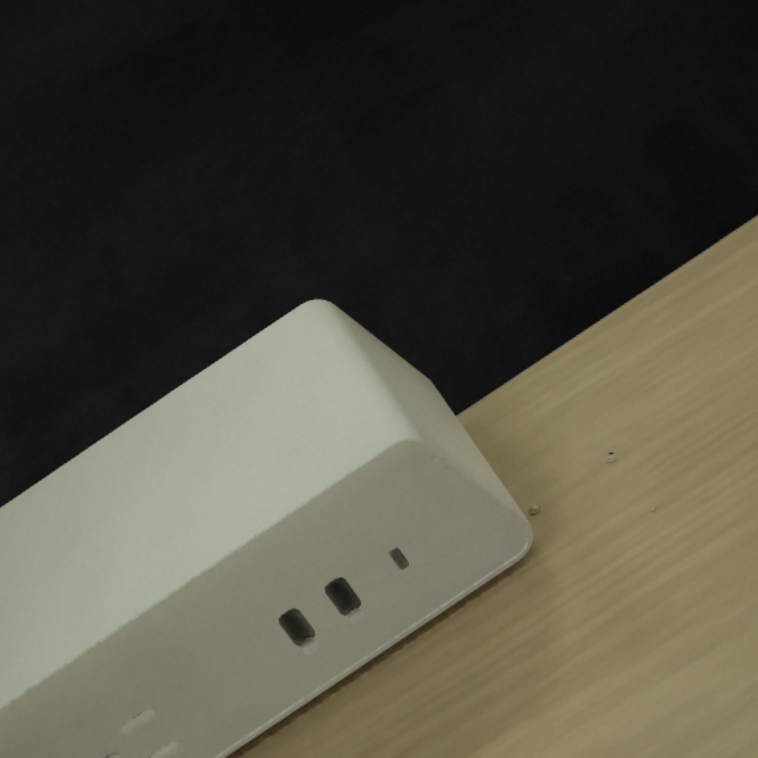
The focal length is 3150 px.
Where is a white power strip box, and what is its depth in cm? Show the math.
Location: (88, 705)
Edges: (56, 470), (242, 746)
Apparent size = sqrt((242 - 56)**2 + (746 - 470)**2) = 333 px
Real size ~ 9.0 cm
Depth = focal length * real size / apparent size = 3150 * 9.0 / 333 = 85.1 cm
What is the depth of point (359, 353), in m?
0.806
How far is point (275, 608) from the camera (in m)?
0.783
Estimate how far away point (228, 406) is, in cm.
81.3
